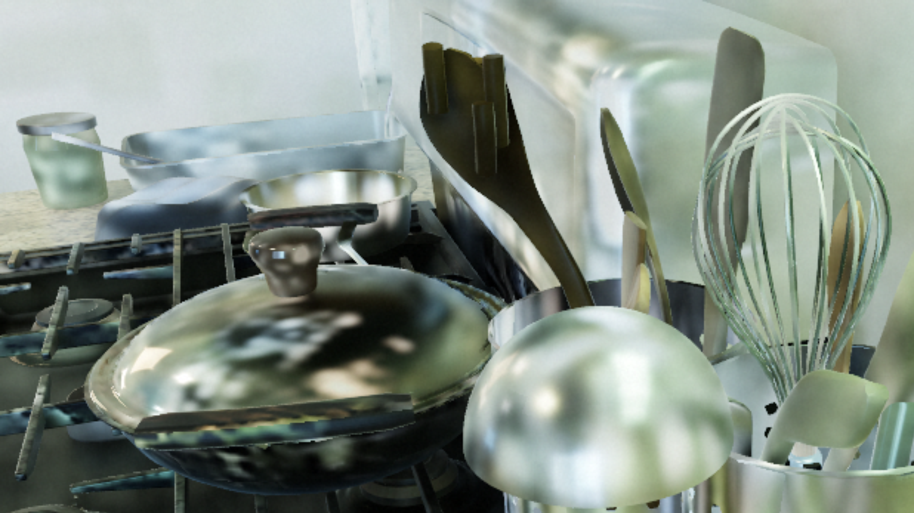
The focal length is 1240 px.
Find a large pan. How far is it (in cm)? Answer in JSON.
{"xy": [321, 456], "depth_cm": 69.8}
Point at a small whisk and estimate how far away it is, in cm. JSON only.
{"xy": [787, 123], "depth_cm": 44.2}
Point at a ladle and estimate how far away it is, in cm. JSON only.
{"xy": [587, 417], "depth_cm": 36.6}
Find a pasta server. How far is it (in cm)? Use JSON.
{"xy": [494, 153], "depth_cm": 58.4}
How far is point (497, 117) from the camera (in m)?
0.58
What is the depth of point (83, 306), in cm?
117.8
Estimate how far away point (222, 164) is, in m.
1.54
